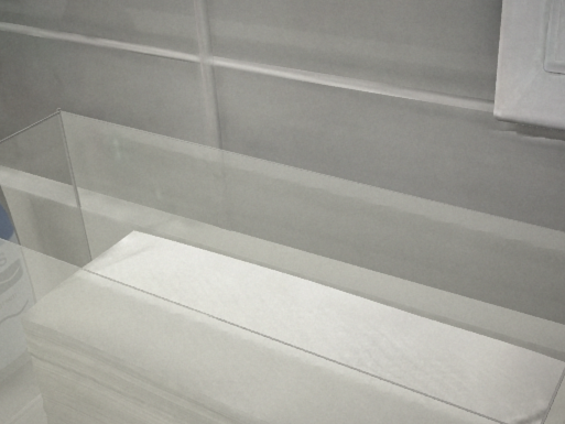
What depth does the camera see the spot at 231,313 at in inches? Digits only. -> 14.1
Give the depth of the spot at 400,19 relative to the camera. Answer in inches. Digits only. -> 13.2
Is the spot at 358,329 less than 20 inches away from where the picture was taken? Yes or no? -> yes
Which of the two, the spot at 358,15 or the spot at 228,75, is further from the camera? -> spot at 228,75
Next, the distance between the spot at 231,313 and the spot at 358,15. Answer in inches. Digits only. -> 5.6
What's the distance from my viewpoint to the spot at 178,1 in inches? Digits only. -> 15.5
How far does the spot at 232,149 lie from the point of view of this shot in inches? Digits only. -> 16.5
